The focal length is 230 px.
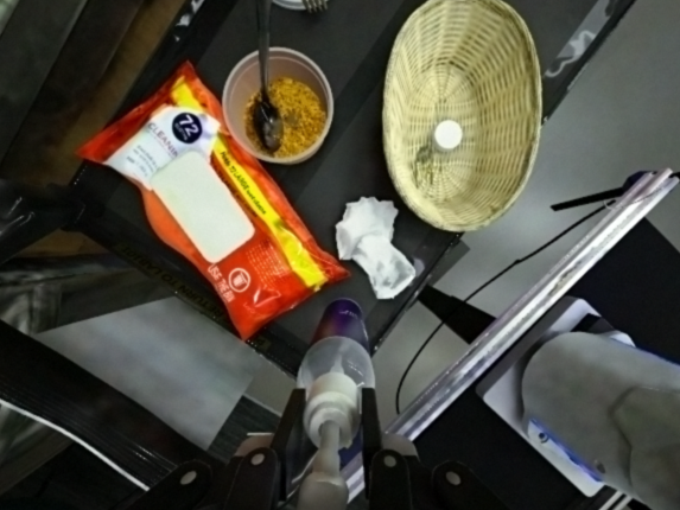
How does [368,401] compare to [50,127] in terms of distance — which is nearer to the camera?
[368,401]

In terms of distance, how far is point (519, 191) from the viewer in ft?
0.761

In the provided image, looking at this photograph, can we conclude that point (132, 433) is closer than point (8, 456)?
Yes

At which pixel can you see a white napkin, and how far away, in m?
(370, 252), 0.275 m

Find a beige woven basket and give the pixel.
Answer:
(439, 72)

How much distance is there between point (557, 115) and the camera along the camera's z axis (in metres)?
1.046

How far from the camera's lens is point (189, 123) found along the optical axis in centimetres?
25.1

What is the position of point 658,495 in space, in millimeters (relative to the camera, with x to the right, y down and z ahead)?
(257, 194, 167)

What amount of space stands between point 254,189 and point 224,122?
0.082 metres

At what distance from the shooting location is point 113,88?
33.7cm

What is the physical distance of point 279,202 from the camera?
25.7cm

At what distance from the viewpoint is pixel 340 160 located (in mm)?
289

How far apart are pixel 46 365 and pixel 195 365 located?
0.155 m

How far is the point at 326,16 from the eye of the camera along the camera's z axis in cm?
28.2

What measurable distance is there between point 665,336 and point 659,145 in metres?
1.426

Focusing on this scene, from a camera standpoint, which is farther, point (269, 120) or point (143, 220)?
point (143, 220)

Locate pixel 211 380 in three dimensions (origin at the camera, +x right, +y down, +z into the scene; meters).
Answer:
(-0.179, 0.179, 0.331)

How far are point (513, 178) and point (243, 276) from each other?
0.310 meters

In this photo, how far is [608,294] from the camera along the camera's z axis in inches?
12.54

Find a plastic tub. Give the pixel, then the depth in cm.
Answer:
(280,64), 26.2 cm
